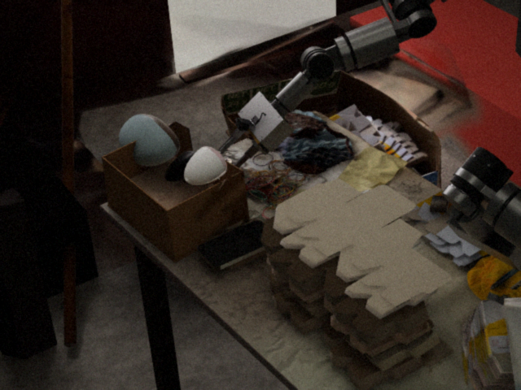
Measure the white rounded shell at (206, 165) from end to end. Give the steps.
Physical size ≈ 9.1 cm
Edges: (189, 183), (219, 153)
Apparent size = √((219 - 189)² + (183 - 153)²) = 42 px
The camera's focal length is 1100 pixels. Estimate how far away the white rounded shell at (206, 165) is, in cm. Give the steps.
Depth = focal length × physical size / apparent size = 1100 × 9.1 / 42 = 238.3 cm
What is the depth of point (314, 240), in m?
2.07
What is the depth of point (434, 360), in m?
2.01
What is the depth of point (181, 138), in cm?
245.8
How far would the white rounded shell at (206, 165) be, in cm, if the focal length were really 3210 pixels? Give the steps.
Depth = focal length × physical size / apparent size = 3210 × 9.1 / 42 = 695.5 cm
